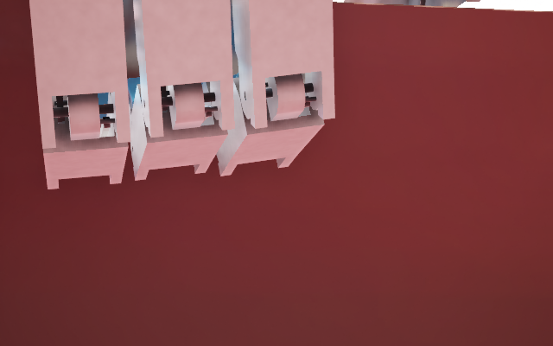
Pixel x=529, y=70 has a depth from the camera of 44 centimetres.
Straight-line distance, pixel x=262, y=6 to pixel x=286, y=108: 4 centimetres.
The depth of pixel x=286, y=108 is 34 centimetres.
